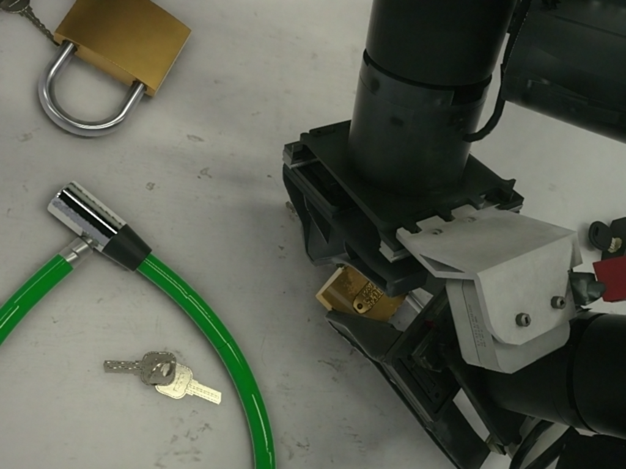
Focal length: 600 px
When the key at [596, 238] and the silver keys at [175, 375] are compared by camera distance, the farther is the key.
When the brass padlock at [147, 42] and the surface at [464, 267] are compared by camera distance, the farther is the brass padlock at [147, 42].
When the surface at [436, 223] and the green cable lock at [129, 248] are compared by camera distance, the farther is the green cable lock at [129, 248].
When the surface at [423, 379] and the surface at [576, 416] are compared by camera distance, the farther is the surface at [423, 379].
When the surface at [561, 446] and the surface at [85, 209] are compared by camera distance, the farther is the surface at [85, 209].
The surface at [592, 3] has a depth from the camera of 20.0 cm.
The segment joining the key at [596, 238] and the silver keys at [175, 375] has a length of 36.4 cm.
